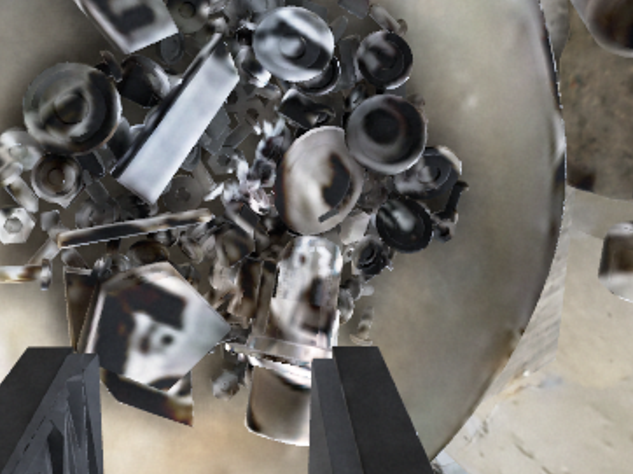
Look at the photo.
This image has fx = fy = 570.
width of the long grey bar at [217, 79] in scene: 0.012 meters
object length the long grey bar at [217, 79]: 0.039 meters
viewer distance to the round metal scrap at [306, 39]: 0.136 meters
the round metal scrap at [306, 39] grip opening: 0.020 meters
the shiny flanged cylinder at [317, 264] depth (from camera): 0.149 meters
